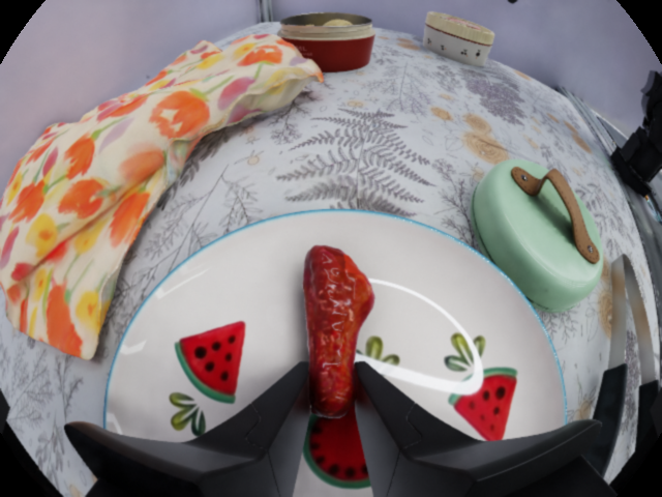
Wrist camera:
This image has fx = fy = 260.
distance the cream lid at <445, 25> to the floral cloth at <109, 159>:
0.441 m
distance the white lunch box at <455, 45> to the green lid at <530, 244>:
0.359 m
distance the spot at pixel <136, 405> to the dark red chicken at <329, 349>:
0.093 m
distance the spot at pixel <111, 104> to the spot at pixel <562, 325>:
0.497 m
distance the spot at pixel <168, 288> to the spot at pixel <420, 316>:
0.113 m
